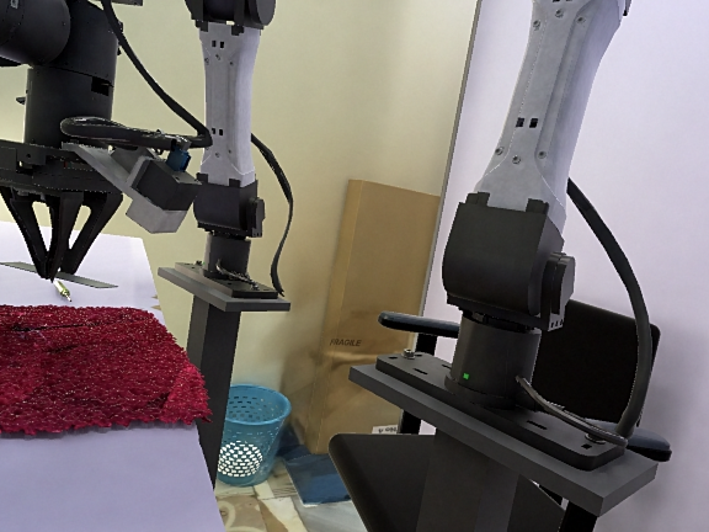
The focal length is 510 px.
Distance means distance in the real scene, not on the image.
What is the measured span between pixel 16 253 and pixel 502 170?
72.8cm

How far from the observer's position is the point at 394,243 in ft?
6.821

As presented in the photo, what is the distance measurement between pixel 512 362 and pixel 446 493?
0.115 m

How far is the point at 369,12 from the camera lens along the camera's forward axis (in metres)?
2.006

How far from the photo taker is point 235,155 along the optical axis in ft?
2.165

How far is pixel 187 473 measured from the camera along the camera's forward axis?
0.261m

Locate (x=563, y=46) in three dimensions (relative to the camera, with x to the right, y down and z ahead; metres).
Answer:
(0.153, -0.161, 0.366)

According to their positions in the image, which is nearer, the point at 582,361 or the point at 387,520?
the point at 387,520

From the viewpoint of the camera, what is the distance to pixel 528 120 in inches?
14.41

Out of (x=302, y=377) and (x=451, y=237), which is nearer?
(x=451, y=237)

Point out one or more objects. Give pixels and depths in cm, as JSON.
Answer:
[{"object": "red shag mat", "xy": [5, 345], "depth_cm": 38.1}, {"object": "blue basket", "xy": [244, 464], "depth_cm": 180.5}]

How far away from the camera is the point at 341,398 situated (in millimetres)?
2094

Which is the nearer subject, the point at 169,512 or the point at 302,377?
the point at 169,512

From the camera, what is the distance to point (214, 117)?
64.4 centimetres

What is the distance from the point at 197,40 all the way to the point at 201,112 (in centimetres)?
22.5

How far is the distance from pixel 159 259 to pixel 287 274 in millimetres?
488

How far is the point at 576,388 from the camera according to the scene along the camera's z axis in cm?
110.6

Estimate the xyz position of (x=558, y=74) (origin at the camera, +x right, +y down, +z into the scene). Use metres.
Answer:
(0.148, -0.139, 0.364)
